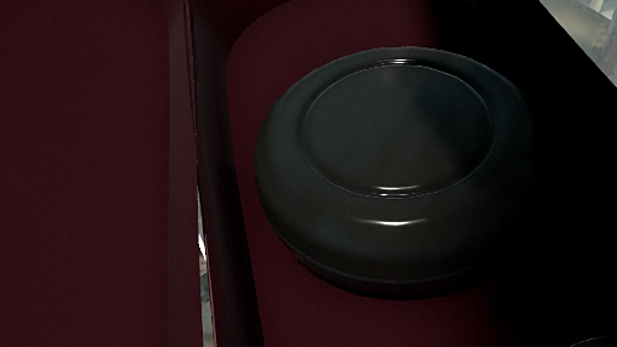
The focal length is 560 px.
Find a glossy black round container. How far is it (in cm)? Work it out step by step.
Pixel: (337, 165)
Endpoints: (253, 169), (547, 169)
Span in pixels = 547 - 253 = 294 px
Actual span ≈ 5.8 cm
Depth = focal length × actual span / span in pixels = 560 × 5.8 / 294 = 11.0 cm
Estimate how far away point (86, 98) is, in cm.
13.9
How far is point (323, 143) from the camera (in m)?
0.11
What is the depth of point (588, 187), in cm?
12.6
